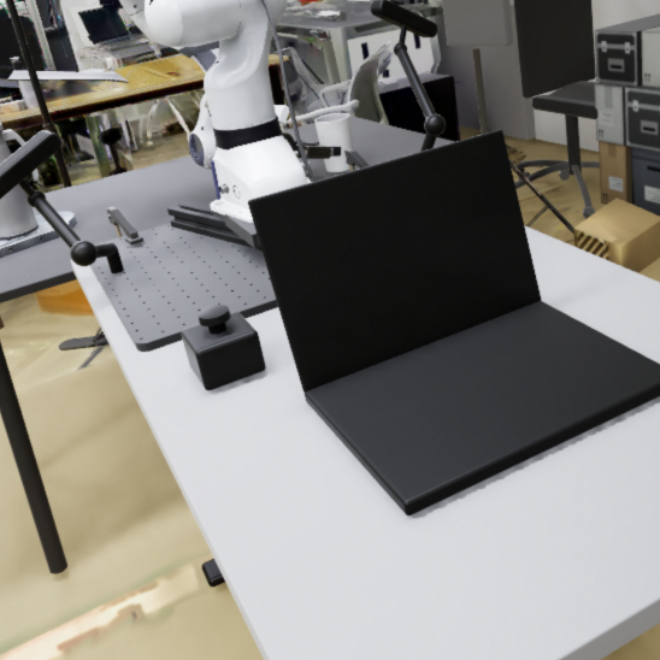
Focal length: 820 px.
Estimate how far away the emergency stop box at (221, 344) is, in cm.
101.7
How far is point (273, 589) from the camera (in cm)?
69.5
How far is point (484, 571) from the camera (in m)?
0.68
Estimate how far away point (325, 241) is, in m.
0.94
